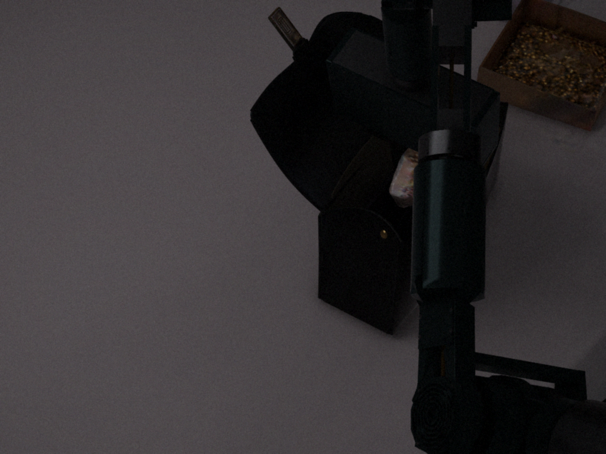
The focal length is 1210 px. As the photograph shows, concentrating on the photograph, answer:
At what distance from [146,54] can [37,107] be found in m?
0.15

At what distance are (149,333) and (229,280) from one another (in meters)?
0.10

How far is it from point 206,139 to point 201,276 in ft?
0.66

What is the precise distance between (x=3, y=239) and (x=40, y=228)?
4.1 cm

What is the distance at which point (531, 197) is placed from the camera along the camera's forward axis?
1365 mm

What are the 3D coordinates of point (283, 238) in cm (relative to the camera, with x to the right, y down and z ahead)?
(-2.1, 1.3, 133.2)

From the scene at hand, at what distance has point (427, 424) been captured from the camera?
0.84 meters

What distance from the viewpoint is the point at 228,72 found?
149.8cm

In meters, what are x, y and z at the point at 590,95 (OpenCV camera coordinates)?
(0.346, -0.158, 1.458)

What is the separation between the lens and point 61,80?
1.49m

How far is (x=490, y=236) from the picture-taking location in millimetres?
1330

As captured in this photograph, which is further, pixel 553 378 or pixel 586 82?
pixel 586 82

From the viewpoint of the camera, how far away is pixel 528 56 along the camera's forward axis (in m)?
1.50

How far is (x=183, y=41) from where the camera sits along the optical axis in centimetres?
153.5

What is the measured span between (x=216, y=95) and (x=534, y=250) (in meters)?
0.43

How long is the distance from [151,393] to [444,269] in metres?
0.46

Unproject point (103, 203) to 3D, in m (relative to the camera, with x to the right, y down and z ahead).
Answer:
(-0.225, -0.026, 1.367)

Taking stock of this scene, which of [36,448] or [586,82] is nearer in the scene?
[36,448]

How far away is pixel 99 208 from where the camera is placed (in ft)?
4.47

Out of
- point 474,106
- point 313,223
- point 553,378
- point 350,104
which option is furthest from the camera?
point 313,223

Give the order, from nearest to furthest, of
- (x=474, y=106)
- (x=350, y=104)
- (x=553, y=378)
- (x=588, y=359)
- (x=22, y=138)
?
(x=553, y=378) < (x=474, y=106) < (x=350, y=104) < (x=588, y=359) < (x=22, y=138)

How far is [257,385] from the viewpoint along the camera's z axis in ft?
3.98

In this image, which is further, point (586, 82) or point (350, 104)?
point (586, 82)
